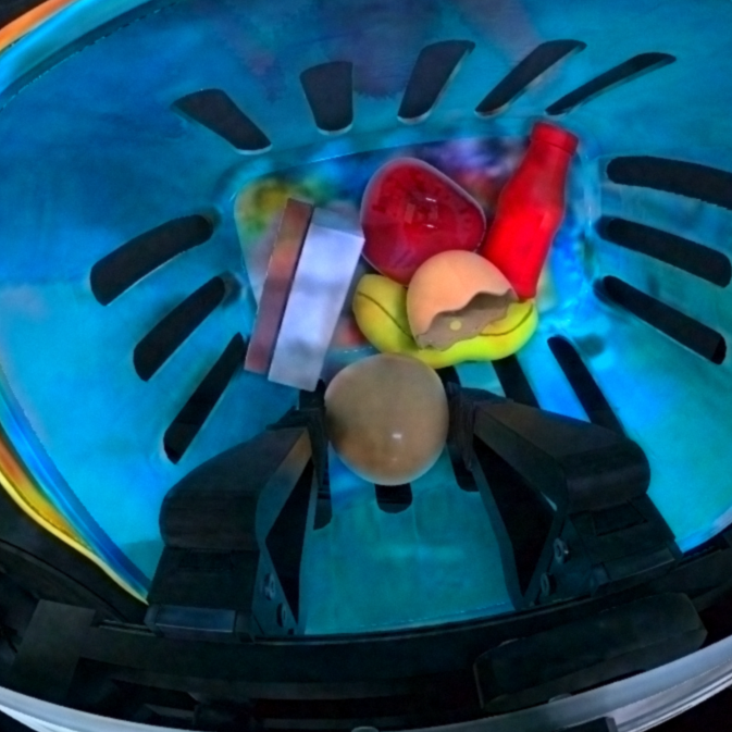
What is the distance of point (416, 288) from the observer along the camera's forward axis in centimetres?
15.7

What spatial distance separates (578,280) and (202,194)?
186 millimetres

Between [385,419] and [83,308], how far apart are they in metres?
0.091

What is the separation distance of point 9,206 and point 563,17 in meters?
0.127

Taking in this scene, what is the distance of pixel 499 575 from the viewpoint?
13.4 centimetres

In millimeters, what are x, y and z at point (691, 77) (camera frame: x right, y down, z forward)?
(104, -90, 87)

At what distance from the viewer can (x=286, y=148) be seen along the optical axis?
0.162 metres

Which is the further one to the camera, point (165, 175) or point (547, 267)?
point (547, 267)

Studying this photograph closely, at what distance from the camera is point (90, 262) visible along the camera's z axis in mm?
102

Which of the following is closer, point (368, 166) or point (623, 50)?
point (623, 50)

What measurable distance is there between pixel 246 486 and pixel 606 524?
0.224ft

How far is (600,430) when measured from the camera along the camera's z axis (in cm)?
8.5

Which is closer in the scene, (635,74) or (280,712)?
(280,712)

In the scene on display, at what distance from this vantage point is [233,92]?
8.9cm

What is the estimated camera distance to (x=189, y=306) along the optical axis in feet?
0.665

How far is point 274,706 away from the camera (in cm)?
6.5

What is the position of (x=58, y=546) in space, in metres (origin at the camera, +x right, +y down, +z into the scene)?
(-0.142, 0.085, 0.152)
